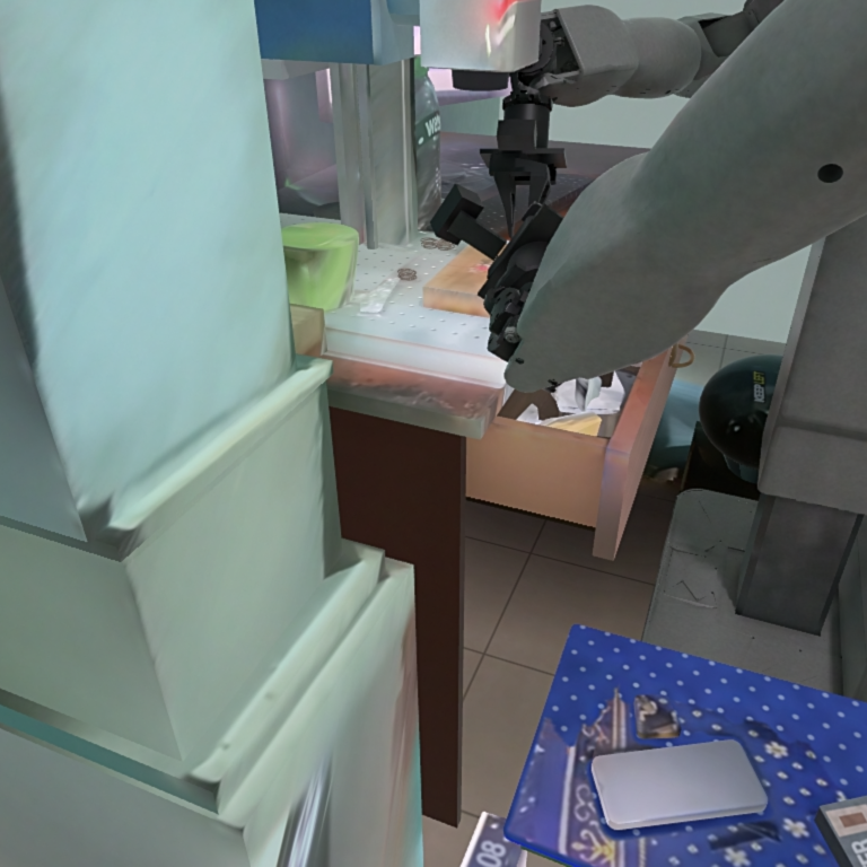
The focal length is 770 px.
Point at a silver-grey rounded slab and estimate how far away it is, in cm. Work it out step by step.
Location: (618, 777)
Opposite edges: (598, 794), (756, 774)
Span in pixels = √((756 - 598)² + (794 - 774)²) = 159 px
True span ≈ 15.8 cm
Distance from the camera = focal length · true span / span in pixels = 770 · 15.8 / 159 = 76.5 cm
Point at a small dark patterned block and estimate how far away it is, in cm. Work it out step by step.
Location: (649, 711)
Opposite edges: (655, 694), (659, 738)
Span in pixels = √((659 - 655)² + (738 - 694)²) = 44 px
True span ≈ 4.9 cm
Distance from the camera = focal length · true span / span in pixels = 770 · 4.9 / 44 = 85.8 cm
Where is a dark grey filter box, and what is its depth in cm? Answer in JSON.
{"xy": [857, 833], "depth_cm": 68.3}
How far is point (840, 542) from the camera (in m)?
1.049
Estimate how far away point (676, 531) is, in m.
1.340
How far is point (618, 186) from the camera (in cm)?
45.3
